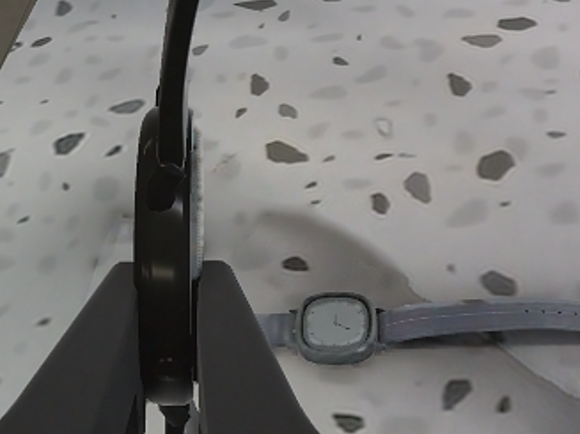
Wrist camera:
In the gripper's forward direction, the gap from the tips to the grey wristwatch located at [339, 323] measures 0.179 m.
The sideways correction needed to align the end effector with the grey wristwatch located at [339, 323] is 0.057 m right.
